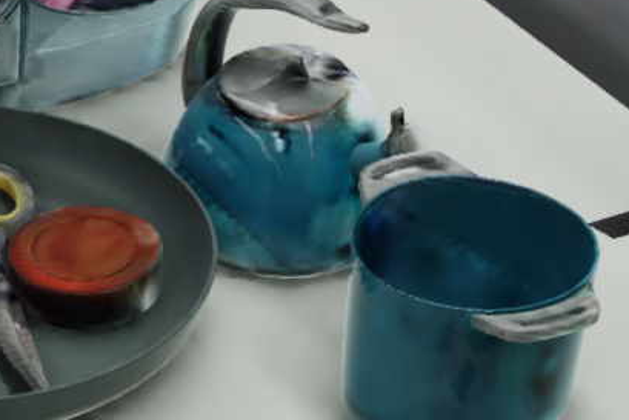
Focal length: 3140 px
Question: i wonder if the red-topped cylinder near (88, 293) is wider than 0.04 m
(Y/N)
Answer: Y

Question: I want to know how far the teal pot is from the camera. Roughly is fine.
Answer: 1.5 m

